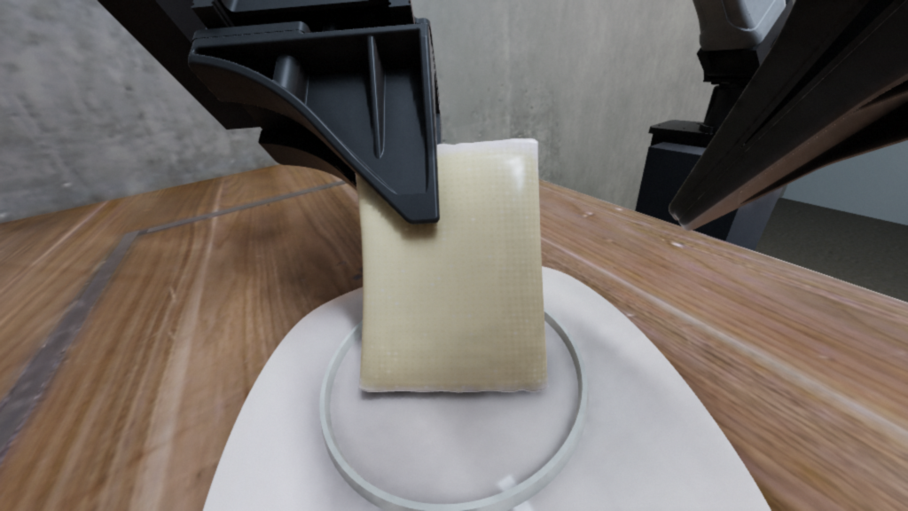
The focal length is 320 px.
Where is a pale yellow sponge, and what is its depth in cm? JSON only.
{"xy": [455, 324], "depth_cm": 13.0}
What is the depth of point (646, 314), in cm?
20.5
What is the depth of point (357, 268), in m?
0.285
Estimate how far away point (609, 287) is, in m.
0.230
